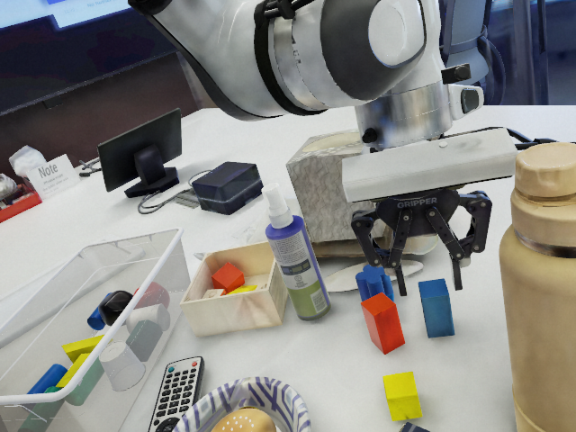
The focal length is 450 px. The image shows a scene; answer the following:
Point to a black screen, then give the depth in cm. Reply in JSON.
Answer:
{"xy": [130, 150], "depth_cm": 123.8}

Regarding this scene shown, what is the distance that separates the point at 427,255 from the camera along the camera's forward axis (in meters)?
0.655

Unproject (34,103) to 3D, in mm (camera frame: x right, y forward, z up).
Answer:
(-954, 1695, 425)

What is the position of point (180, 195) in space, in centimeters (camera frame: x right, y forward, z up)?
(-28.3, 118.3, 5.3)

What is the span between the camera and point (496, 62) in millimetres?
2104

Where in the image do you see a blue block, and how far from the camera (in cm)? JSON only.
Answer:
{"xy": [436, 322], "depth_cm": 50.4}

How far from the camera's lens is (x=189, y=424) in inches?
18.39

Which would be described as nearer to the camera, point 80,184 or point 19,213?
point 19,213

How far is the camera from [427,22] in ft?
1.207

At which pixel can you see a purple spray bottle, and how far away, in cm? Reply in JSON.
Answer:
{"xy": [301, 271], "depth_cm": 56.6}

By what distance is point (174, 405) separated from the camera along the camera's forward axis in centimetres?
51.2

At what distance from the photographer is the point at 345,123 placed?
52.08 inches

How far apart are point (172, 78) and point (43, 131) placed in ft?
2.024

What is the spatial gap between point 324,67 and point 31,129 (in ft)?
5.973

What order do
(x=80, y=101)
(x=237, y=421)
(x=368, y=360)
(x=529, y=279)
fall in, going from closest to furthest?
(x=529, y=279) < (x=237, y=421) < (x=368, y=360) < (x=80, y=101)

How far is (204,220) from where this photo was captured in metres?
1.008

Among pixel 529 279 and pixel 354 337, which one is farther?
pixel 354 337

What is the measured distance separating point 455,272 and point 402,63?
0.246 meters

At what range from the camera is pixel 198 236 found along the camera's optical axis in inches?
37.12

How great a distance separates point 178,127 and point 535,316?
117.5 centimetres
